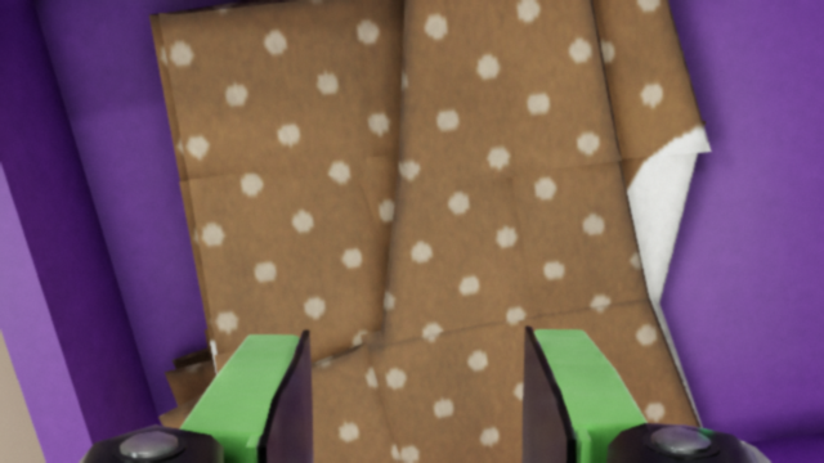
> vertical offset, wrist-cam image, gripper line to point (339, 166)
up by 0.6 inches
> What is the depth gap between the gripper fingertips and point (466, 392), along the approach direction only?
9.8 inches
> Which way should the end effector shift to line up with point (466, 392), left or right?
right
> Tell me how far the end effector's fingertips are from point (53, 356).
10.5 inches
> Please report the left/right offset of point (339, 166) from the gripper.
left by 1.2 inches
> What is the depth gap between the gripper fingertips and point (339, 166), along the approach direction only?
9.5 inches
